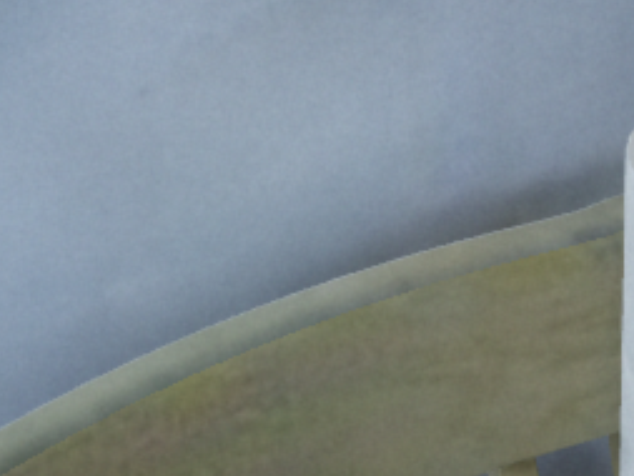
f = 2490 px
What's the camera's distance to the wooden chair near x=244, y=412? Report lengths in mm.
1042 mm.
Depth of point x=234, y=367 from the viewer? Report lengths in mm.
1035 mm.
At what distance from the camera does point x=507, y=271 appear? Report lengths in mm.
1086 mm.
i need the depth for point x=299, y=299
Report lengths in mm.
1063 mm.
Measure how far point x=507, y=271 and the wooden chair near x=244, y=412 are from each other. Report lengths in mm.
135 mm.
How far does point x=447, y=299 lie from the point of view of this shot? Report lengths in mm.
1078 mm.
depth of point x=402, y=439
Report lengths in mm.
1085 mm.
